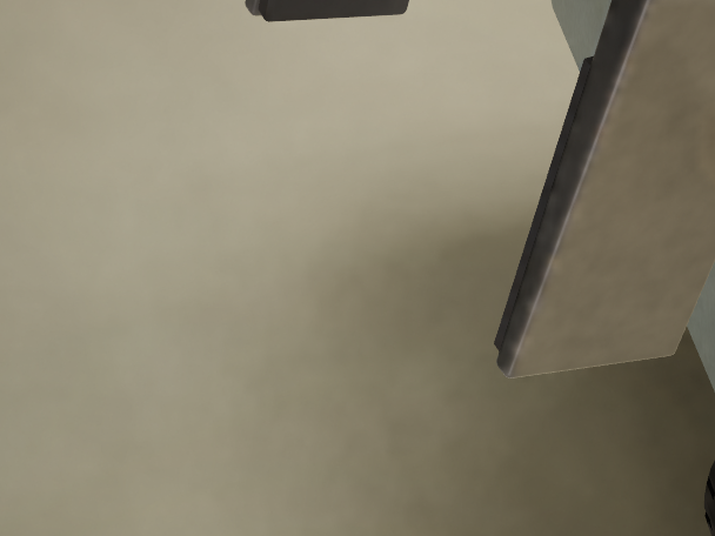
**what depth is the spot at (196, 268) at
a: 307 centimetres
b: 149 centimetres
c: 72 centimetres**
b

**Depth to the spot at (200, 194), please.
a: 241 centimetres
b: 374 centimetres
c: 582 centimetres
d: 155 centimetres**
d

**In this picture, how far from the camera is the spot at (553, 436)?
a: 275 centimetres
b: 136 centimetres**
b

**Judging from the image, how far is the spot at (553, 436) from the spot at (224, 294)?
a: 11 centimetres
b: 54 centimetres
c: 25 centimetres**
c

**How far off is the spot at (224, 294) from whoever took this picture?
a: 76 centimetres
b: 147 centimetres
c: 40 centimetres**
b

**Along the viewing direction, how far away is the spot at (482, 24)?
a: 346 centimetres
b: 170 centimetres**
b

